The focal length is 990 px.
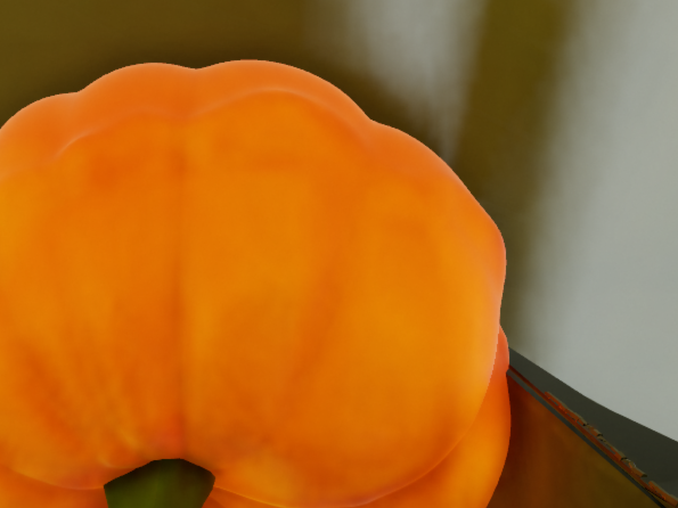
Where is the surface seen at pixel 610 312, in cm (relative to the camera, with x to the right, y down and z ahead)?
(4.7, 1.0, 17.5)

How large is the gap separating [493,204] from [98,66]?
66 mm

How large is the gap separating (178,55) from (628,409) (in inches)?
4.12

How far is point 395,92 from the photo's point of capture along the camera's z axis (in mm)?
152

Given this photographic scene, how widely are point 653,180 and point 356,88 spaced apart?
5.1 centimetres

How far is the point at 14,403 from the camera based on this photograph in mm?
99

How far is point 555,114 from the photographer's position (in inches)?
6.15

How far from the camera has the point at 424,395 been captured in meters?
0.103

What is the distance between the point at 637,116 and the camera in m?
0.158

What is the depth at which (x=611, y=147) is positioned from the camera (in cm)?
16.0

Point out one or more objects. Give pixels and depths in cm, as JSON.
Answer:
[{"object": "orange pumpkin", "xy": [47, 352], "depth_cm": 9.7}]

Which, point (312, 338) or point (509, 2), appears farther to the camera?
point (509, 2)

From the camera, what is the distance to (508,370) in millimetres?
129

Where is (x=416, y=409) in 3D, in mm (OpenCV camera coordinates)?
(8, 16, 103)

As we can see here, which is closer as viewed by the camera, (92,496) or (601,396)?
(92,496)

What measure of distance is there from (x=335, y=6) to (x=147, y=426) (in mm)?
73

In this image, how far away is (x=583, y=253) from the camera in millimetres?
169

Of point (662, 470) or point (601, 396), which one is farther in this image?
point (601, 396)
